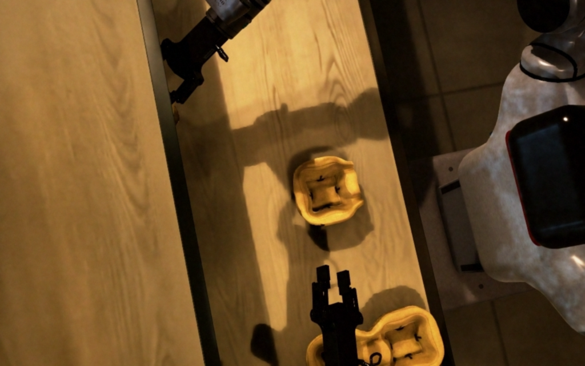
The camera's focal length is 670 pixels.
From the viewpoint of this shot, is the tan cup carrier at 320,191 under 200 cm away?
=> yes
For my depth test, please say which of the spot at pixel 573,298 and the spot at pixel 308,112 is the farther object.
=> the spot at pixel 308,112
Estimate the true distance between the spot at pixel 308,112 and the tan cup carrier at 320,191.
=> 14.5 cm
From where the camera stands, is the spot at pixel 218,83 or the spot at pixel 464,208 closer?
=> the spot at pixel 218,83
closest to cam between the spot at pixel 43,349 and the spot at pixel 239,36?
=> the spot at pixel 43,349
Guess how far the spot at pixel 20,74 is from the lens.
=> 86.7 cm
